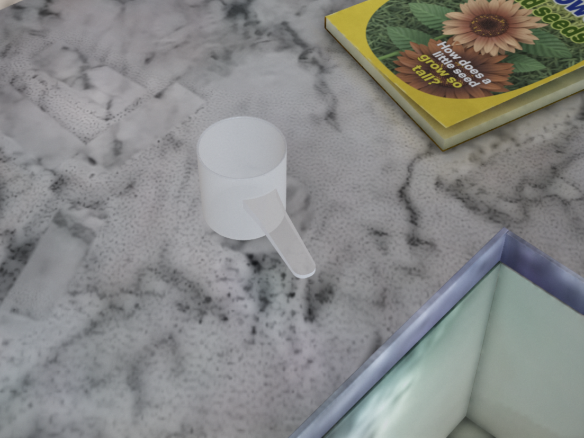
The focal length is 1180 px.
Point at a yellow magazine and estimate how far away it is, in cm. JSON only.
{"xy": [457, 81], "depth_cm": 68.5}
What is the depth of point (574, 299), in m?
0.455
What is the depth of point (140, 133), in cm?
68.5
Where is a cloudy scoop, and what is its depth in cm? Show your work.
Pixel: (258, 205)
Edge pixels: (202, 213), (286, 193)
Size in pixels = √((286 − 202)² + (213 − 193)²) = 86 px
True size ≈ 4.6 cm
Depth = focal length × true size ÷ size in pixels = 1180 × 4.6 ÷ 86 = 63.1 cm
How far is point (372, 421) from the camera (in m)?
0.452
